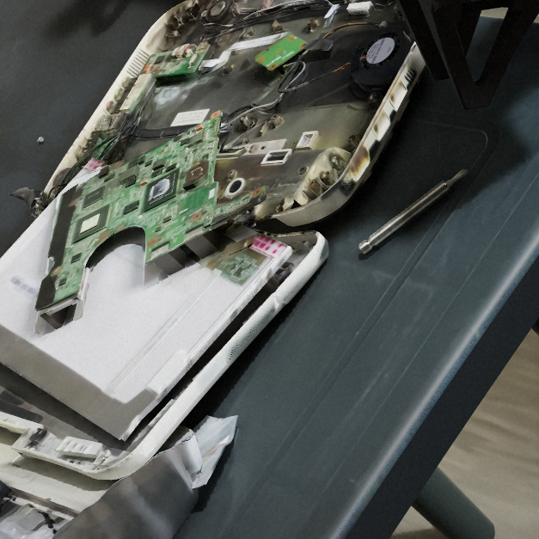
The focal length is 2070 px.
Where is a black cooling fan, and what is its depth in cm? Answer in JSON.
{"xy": [388, 42], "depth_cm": 126.5}
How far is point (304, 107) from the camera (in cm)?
129.9
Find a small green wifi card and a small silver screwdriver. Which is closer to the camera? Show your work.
Small green wifi card: pixel (278, 52), depth ~ 134.6 cm
Small silver screwdriver: pixel (388, 229), depth ~ 116.3 cm
Compare the depths: 116.3 < 134.6
Closer: small silver screwdriver
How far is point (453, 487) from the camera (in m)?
1.973
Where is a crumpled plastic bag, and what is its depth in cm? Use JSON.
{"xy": [157, 496], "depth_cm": 109.2}
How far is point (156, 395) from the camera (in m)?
1.151
